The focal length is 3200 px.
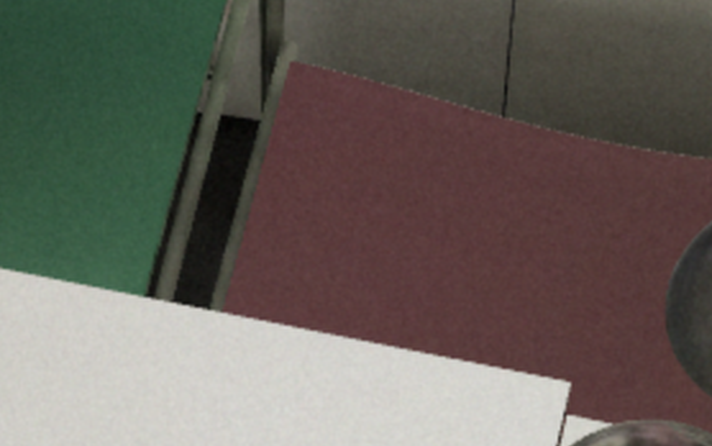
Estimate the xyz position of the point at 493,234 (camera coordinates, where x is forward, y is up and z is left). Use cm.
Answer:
(186.3, -0.7, -8.0)

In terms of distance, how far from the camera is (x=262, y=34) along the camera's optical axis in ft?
6.861

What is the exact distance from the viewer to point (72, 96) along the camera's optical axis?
191.5 cm

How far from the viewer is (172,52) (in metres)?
1.938

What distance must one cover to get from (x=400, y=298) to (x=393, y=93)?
6.56 inches

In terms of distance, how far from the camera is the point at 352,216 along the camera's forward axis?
185.2cm

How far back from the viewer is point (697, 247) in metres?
1.152

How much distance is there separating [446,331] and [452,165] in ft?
0.442

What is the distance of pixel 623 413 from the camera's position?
1.772 metres

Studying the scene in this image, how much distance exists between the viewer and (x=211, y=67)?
1985mm

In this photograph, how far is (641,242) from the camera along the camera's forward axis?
1.874 metres

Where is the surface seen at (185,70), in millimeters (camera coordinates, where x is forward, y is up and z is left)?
(1927, 91, 102)

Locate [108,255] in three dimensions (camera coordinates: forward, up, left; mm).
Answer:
(1818, -18, 140)

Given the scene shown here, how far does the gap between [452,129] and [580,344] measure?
0.592ft

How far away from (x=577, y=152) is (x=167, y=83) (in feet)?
0.818

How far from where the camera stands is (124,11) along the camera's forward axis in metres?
1.968

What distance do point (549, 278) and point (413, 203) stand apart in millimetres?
92

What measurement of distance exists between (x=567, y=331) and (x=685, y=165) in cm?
16.6
